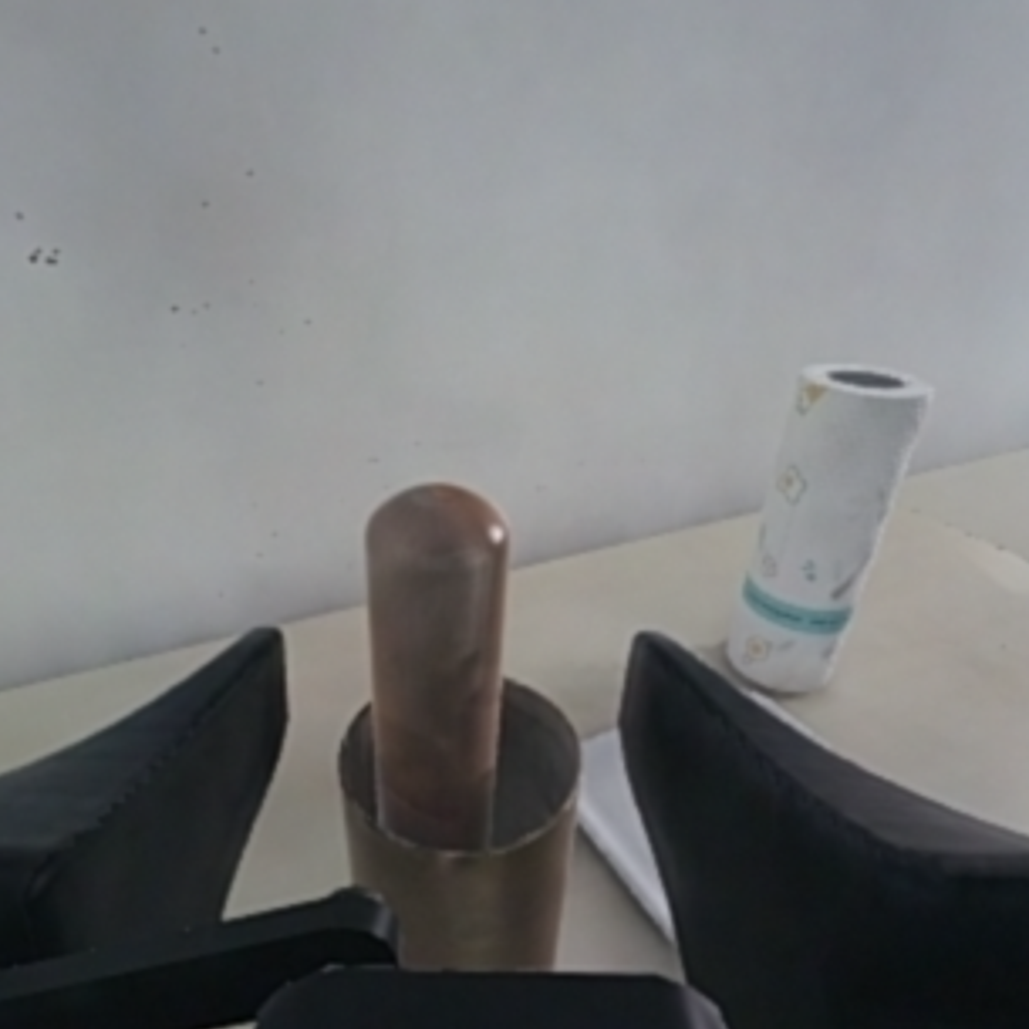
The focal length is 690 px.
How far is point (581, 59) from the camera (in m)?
0.51
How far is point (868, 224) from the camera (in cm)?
70.2
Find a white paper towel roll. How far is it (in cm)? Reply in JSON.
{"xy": [828, 551], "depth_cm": 48.8}
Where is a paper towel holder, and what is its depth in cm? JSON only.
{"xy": [453, 538], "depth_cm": 11.2}
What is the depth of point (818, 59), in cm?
59.2
